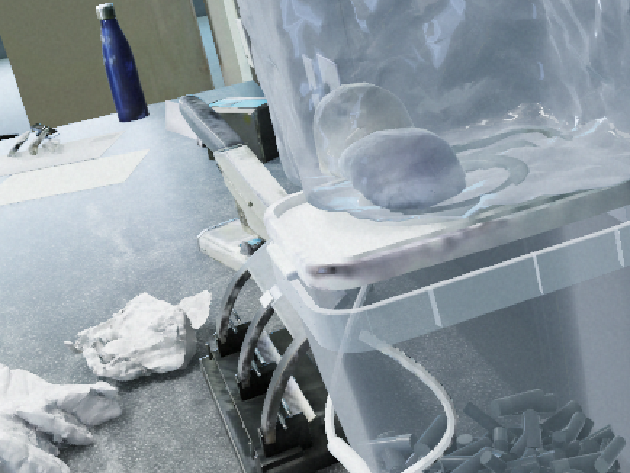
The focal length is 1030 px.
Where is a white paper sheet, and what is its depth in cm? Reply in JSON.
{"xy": [28, 180], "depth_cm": 199.1}
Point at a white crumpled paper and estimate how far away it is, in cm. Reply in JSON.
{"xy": [137, 327], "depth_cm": 109.6}
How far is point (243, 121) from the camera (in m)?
1.802
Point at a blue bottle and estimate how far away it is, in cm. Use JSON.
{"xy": [127, 76], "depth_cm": 232.7}
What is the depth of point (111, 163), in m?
2.005
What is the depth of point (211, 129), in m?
1.305
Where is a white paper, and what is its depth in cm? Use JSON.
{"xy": [64, 153], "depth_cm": 216.3}
